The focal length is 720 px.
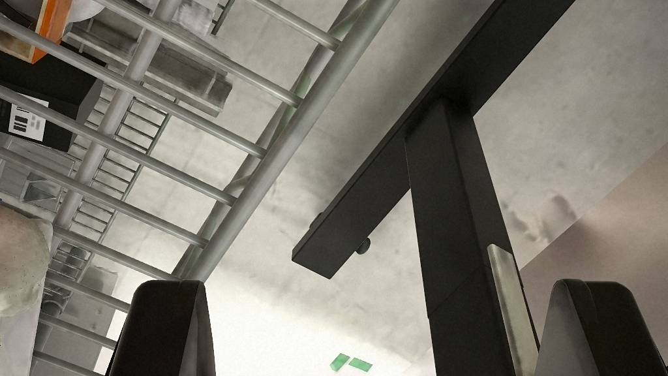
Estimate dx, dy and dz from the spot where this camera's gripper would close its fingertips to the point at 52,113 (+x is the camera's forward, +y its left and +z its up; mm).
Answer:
(114, 84, 38)

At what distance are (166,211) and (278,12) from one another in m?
1.001

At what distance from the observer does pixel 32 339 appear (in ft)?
0.797

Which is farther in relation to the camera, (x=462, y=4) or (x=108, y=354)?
(x=108, y=354)

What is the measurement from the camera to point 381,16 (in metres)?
0.175

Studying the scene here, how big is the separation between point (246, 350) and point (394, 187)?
0.519 m

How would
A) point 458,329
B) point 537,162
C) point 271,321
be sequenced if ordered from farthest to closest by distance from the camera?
point 271,321
point 537,162
point 458,329

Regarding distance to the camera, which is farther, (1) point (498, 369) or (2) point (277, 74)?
(2) point (277, 74)

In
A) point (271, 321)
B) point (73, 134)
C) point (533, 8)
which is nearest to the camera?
point (73, 134)

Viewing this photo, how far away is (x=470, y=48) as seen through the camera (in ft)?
2.850

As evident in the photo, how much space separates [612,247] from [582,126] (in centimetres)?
24.6

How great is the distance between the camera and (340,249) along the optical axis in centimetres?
105.2

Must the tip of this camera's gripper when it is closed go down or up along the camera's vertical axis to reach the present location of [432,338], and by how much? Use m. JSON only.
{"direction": "down", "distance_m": 0.119}

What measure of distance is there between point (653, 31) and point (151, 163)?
0.910m

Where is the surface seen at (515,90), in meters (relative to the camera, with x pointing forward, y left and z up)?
(1.010, -0.256, 0.137)

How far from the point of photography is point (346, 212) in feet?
3.326

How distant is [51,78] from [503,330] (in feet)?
1.705

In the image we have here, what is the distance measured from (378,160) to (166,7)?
785 millimetres

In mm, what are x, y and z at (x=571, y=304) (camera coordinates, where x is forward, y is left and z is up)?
(74, -25, -12)

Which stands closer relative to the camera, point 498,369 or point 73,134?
point 498,369

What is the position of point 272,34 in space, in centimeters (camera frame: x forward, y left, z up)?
(96.8, 8.3, 20.6)

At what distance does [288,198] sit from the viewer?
3.695ft

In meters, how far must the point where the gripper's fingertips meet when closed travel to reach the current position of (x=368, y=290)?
1.164

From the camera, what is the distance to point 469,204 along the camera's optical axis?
27.89 inches

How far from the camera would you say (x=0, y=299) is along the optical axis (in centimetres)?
20.6

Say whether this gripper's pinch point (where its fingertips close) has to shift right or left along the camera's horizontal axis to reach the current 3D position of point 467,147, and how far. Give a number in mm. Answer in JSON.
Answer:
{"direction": "right", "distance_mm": 147}

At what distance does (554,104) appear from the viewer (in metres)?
1.022
